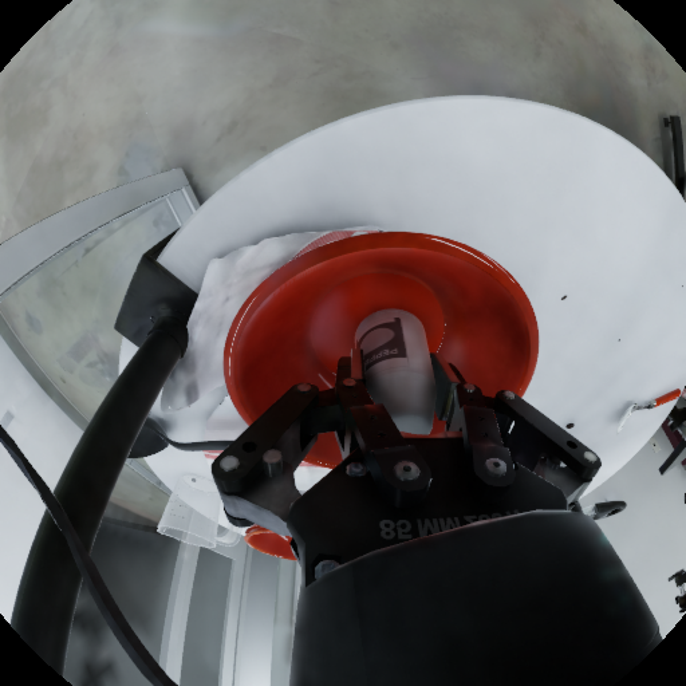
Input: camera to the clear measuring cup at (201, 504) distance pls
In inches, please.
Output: 13 inches.
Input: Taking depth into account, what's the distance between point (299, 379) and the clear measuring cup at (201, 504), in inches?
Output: 11 inches.
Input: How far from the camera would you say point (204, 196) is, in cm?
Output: 79 centimetres.
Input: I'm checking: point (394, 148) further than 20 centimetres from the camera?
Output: No.
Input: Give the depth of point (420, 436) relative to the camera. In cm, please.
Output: 10 centimetres.
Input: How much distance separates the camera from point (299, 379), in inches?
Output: 8 inches.
